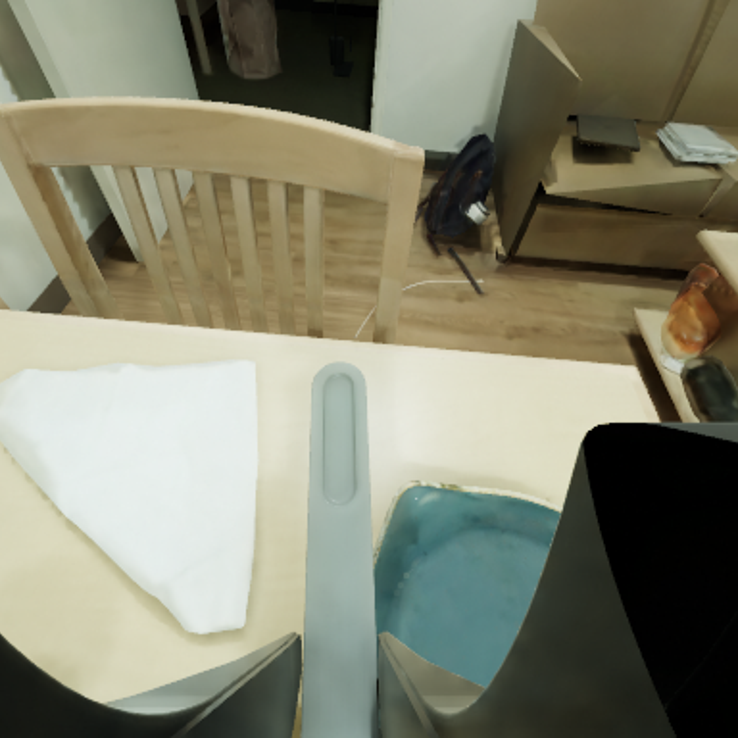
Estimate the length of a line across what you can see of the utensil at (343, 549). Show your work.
Actual size ≈ 1.8 cm
Opposite edges: (307, 549), (372, 549)
Size in pixels = 372 - 307 = 65 px
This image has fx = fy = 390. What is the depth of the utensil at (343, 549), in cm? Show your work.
Depth = focal length * actual size / size in pixels = 390 * 1.8 / 65 = 10.8 cm
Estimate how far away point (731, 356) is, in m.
1.157
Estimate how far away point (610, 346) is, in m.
1.428
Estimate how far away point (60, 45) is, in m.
1.055
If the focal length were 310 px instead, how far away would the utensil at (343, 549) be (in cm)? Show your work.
Depth = focal length * actual size / size in pixels = 310 * 1.8 / 65 = 8.6 cm
